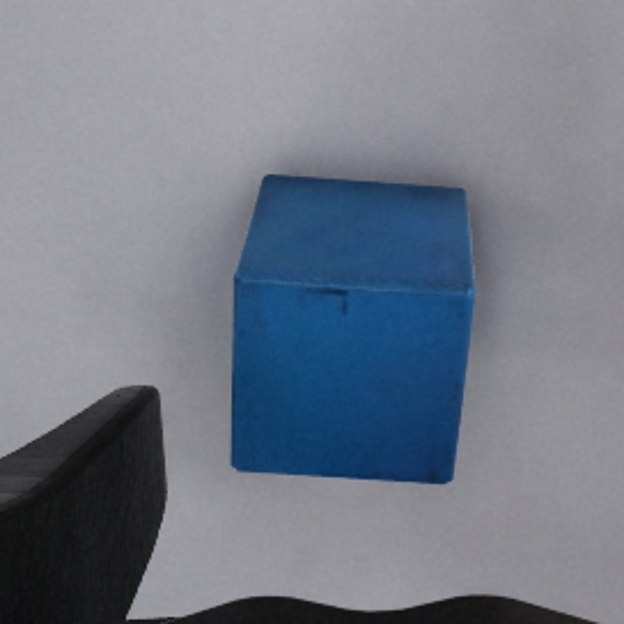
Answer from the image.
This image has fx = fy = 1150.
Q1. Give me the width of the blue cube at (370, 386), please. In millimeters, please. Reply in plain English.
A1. The real-world width of the blue cube at (370, 386) is close to 49 mm.

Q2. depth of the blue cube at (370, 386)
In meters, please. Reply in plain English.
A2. The depth of the blue cube at (370, 386) is 0.242 m.

